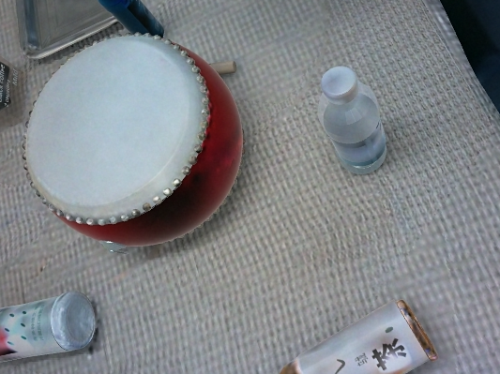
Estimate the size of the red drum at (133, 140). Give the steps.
Real span ≈ 23.9 cm
Opposite edges: (46, 82), (226, 202)
Apparent span = √((226 − 46)² + (202 − 82)²) = 216 px
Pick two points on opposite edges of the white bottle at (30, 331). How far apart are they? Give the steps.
Real span ≈ 6.0 cm
Opposite edges: (24, 303), (36, 356)
Apparent span = √((36 − 24)² + (356 − 303)²) = 54 px
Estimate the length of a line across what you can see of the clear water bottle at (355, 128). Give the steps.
Real span ≈ 5.0 cm
Opposite edges: (330, 138), (380, 120)
Apparent span = √((380 − 330)² + (138 − 120)²) = 53 px
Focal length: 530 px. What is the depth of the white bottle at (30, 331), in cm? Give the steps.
Depth = focal length × real span ÷ apparent span = 530 × 6.0 ÷ 54 = 58.9 cm
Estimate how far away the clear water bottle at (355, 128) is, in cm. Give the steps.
Depth = focal length × real span ÷ apparent span = 530 × 5.0 ÷ 53 = 50.0 cm
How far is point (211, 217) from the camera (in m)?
0.613
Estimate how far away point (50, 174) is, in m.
0.548
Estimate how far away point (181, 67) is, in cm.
54.9
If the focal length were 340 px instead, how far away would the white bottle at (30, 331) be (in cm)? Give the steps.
Depth = focal length × real span ÷ apparent span = 340 × 6.0 ÷ 54 = 37.8 cm
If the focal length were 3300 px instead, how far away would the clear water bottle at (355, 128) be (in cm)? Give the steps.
Depth = focal length × real span ÷ apparent span = 3300 × 5.0 ÷ 53 = 311.3 cm
